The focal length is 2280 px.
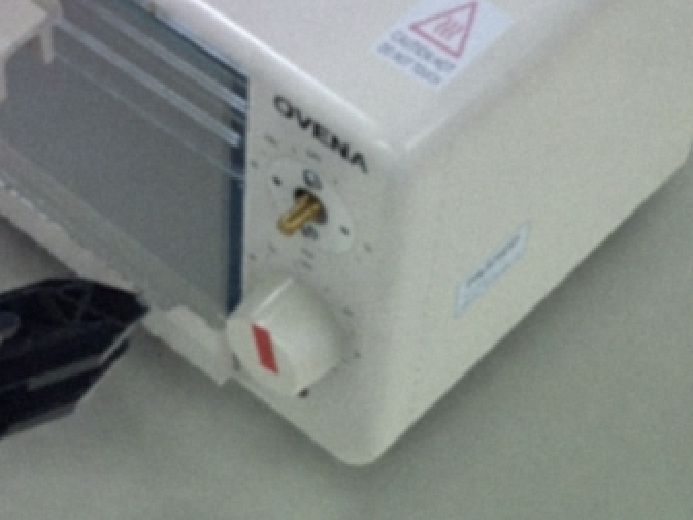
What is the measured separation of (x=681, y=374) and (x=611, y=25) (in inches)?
6.51

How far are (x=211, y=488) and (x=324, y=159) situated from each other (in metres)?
0.163

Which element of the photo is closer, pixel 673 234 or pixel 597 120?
pixel 597 120

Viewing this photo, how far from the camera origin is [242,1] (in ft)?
2.018

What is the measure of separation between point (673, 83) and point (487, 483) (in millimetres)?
142

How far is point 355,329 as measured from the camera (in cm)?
65.7

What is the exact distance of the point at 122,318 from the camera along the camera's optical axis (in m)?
0.664

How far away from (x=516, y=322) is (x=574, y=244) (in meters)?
0.032

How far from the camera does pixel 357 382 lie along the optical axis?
0.676 meters

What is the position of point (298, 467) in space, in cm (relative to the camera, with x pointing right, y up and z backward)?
(-1.6, -6.8, -74.0)

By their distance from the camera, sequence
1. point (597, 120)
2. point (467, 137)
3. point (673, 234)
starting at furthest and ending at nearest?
1. point (673, 234)
2. point (597, 120)
3. point (467, 137)

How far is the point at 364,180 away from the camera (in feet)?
1.980

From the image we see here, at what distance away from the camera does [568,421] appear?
757 mm

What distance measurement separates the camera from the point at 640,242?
0.803 meters

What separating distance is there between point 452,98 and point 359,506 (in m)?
0.181

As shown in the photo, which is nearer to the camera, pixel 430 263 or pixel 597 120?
pixel 430 263

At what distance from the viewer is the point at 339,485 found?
0.737m

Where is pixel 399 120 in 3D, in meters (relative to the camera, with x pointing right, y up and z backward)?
(0.014, 0.036, -0.594)

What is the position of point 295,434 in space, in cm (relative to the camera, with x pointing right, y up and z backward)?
(-1.7, -5.7, -74.8)

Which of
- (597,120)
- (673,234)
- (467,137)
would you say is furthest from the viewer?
(673,234)

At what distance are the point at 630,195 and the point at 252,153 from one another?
0.174m

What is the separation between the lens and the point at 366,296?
0.641m
